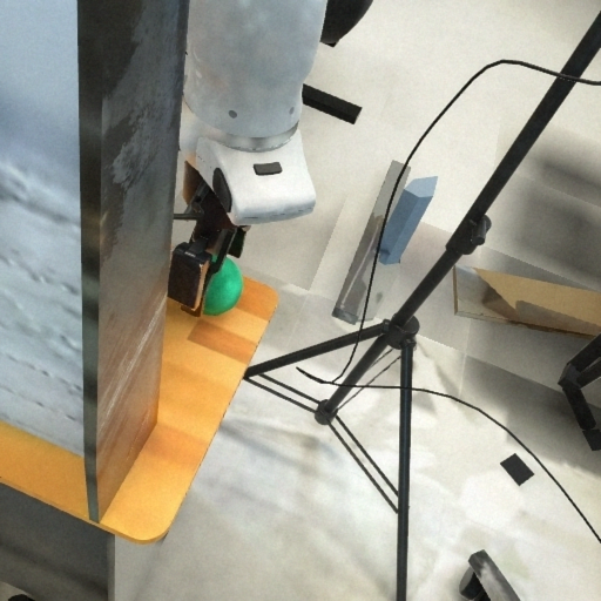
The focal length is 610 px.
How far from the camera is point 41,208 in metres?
0.294

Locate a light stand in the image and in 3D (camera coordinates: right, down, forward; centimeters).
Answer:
(402,328), at (14.9, 4.0, 89.8)

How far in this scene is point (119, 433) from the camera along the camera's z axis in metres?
0.423

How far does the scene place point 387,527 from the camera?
114.2 cm

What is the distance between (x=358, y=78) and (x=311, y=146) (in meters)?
0.464

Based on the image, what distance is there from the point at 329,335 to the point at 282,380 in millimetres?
172

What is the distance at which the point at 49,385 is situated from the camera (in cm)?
43.4

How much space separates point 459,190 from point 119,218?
1.705m

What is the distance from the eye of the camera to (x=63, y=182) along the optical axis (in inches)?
10.84

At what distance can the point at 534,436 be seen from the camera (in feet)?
4.428

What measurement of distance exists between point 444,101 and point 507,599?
5.462 ft

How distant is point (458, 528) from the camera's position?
117.3 centimetres

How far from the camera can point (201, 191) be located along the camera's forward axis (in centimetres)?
46.9

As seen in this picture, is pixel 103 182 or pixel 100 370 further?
pixel 100 370

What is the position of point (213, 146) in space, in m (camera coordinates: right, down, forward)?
(-0.062, -0.109, 0.433)

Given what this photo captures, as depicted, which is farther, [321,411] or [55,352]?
[321,411]

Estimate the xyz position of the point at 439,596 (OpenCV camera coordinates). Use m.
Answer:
(0.246, 0.525, 1.085)

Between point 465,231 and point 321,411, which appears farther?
point 321,411
